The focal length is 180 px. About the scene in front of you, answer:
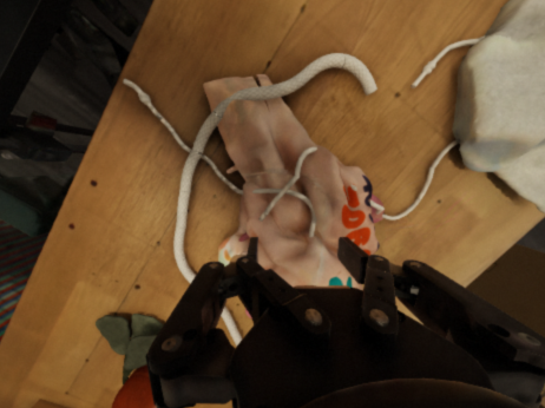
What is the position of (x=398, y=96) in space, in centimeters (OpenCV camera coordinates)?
(15.7, -13.7, 23.1)

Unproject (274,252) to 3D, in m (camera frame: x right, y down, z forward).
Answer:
(0.000, 0.052, 0.185)

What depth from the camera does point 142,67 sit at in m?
0.208

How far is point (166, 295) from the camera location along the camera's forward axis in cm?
28.4

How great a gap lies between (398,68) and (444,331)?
10.80 inches

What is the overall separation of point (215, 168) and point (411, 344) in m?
0.235

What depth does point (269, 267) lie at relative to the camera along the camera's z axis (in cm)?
19.7

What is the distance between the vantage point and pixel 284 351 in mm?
61

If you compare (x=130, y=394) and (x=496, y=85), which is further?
(x=130, y=394)

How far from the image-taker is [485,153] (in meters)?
0.210

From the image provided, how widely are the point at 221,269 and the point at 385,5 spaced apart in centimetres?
32.8

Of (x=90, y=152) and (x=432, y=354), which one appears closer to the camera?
(x=432, y=354)

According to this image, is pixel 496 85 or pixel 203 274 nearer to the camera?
pixel 203 274

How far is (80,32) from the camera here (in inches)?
7.83

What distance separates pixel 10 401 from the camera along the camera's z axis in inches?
12.78

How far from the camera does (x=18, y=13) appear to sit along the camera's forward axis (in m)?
0.168

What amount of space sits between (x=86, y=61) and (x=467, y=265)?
5.589ft
